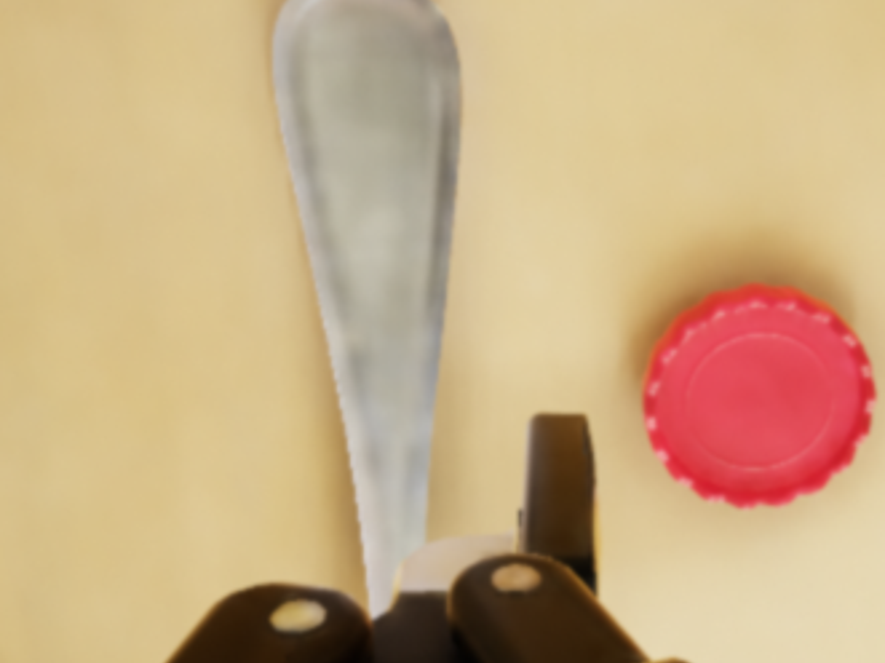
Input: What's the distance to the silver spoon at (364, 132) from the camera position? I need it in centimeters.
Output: 17.5
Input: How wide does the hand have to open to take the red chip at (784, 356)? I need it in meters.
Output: 0.032
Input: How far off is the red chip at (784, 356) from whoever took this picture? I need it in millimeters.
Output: 189
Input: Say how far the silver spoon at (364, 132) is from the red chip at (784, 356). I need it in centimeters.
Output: 6.3
